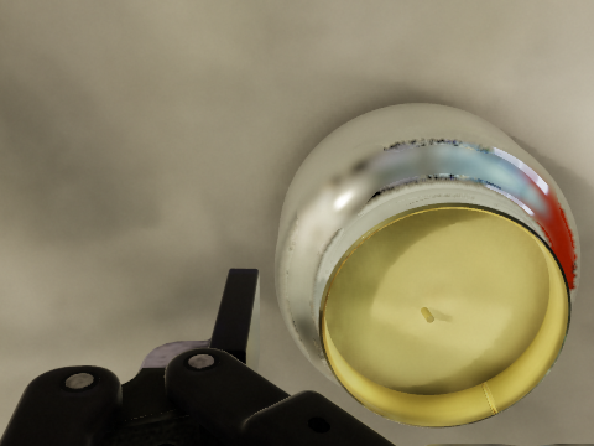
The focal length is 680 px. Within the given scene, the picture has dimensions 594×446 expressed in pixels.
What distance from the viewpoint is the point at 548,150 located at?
0.203 metres

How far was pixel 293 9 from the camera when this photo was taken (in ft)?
0.627

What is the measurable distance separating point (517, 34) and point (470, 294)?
77mm

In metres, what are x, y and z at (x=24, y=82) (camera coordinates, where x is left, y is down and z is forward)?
(0.078, -0.040, 0.200)

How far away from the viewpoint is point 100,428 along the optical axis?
10.1cm

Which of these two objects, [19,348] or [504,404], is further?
[19,348]

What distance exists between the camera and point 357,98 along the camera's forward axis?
0.199 meters

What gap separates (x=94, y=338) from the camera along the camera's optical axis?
0.751 ft

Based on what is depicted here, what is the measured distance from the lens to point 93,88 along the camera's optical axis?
0.200 meters

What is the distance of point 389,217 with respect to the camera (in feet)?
0.486

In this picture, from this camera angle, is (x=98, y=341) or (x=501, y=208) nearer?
(x=501, y=208)

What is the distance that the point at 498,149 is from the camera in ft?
0.535

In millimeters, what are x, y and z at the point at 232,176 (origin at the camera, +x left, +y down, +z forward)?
(20, -14, 208)

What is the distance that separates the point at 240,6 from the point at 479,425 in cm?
16.1

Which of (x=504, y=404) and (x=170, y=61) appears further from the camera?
(x=170, y=61)

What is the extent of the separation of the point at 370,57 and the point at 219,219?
6.7 cm

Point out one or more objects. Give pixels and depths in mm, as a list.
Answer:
- silver jar (392, 231): 163 mm

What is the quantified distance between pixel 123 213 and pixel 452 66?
0.108 metres
